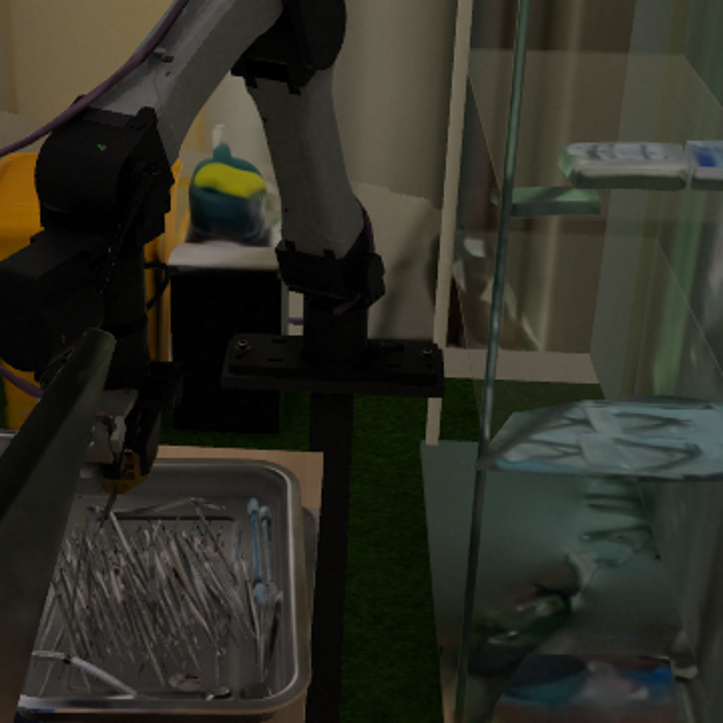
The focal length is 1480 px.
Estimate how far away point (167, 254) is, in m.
2.810
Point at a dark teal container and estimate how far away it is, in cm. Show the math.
Location: (231, 203)
Edges: (227, 132), (227, 247)
Span in the image = 247 - 132 = 115 px
Actual span ≈ 21.0 cm
Distance = focal length · actual span / span in the image = 1480 · 21.0 / 115 = 270.3 cm
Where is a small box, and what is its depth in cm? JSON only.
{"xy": [715, 173], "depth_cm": 166.1}
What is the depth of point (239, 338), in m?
1.446
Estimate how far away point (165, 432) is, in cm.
282.5
